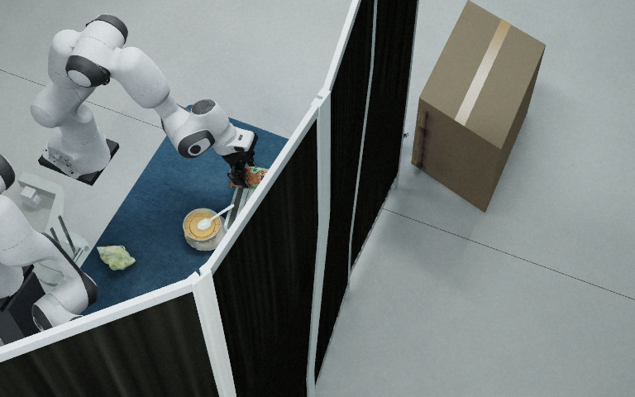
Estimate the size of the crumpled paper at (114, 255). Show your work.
Actual size ≈ 7.3 cm
Endpoints: (105, 263), (124, 247)
Size in pixels = √((124 − 105)² + (263 − 247)²) = 25 px
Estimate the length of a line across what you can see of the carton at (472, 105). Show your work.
Actual size ≈ 69.7 cm
Endpoints: (440, 182), (508, 22)
Size in pixels = √((508 − 440)² + (182 − 22)²) = 174 px
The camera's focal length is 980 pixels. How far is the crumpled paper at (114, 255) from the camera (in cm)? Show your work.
Distance from the camera = focal length × actual size / size in pixels = 980 × 7.3 / 25 = 286.2 cm
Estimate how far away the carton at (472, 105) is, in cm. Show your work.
Distance from the camera = focal length × actual size / size in pixels = 980 × 69.7 / 174 = 392.6 cm
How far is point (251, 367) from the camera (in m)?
2.34
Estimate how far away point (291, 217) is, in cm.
215.2
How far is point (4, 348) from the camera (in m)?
1.71
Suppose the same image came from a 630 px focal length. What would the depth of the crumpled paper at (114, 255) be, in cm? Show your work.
Distance from the camera = focal length × actual size / size in pixels = 630 × 7.3 / 25 = 184.0 cm
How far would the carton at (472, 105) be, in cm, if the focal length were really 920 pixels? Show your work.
Distance from the camera = focal length × actual size / size in pixels = 920 × 69.7 / 174 = 368.5 cm
